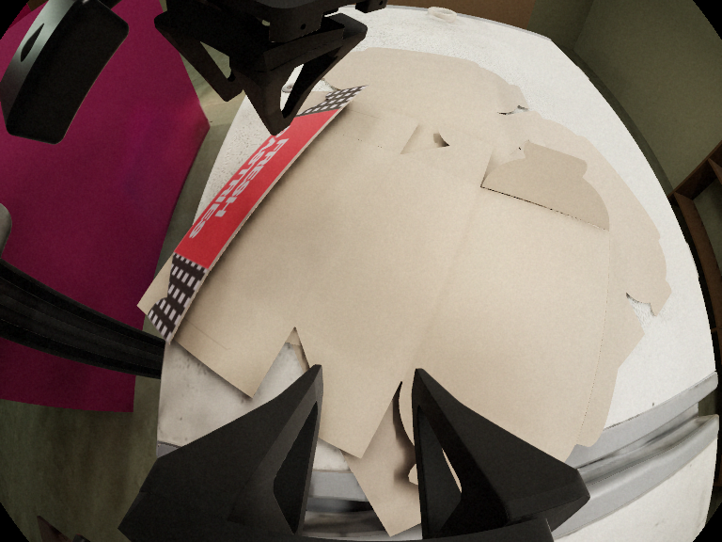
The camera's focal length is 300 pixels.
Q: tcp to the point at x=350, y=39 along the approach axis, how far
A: 0.046 m
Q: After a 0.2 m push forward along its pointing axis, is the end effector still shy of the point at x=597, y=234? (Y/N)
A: N
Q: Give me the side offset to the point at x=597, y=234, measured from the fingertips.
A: right: 0.199 m
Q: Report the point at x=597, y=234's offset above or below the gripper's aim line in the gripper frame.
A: up: 0.037 m
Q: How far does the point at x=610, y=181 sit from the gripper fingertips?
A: 0.382 m
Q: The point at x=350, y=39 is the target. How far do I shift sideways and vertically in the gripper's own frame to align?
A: left: 0.009 m; up: 0.138 m
